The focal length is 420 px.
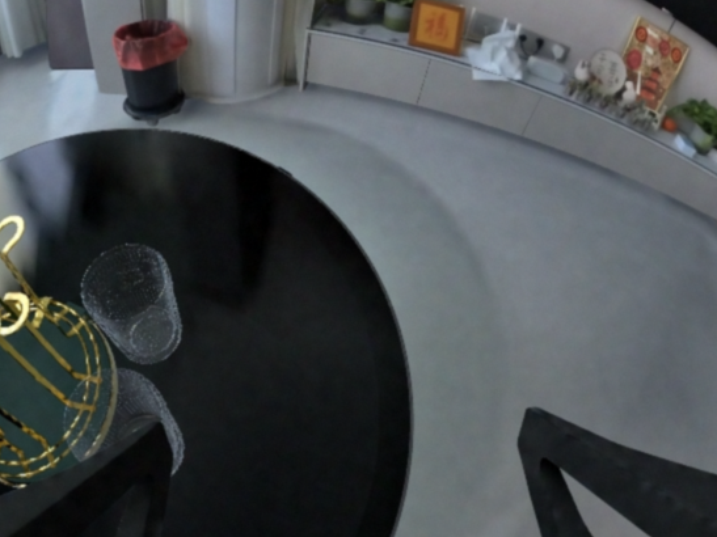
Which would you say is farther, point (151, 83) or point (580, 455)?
point (151, 83)

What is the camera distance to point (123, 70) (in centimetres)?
106.3

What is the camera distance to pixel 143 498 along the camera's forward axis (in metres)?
0.084

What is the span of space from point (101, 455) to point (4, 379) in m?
0.390

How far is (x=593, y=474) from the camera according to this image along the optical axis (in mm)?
70

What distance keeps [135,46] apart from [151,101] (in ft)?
0.693

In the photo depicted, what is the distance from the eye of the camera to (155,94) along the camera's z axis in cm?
114.7

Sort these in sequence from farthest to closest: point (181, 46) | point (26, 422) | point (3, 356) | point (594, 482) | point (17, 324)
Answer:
point (181, 46) > point (3, 356) > point (26, 422) > point (17, 324) > point (594, 482)

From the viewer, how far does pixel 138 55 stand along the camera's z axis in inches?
39.53

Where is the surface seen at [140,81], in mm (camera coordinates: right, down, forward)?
(-670, -588, 1089)

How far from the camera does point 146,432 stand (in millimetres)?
88

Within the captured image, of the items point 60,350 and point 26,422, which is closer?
point 26,422

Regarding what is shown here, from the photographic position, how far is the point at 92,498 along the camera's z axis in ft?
0.200

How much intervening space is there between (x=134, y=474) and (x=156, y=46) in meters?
1.290

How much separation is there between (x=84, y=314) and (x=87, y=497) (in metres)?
0.378

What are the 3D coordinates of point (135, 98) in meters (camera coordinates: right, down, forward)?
(-0.714, -0.556, 1.142)

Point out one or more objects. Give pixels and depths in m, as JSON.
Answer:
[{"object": "gold cup stand", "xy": [25, 373], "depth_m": 0.317}, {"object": "black trash bin", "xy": [150, 46], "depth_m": 1.000}]

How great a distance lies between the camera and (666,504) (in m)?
0.048
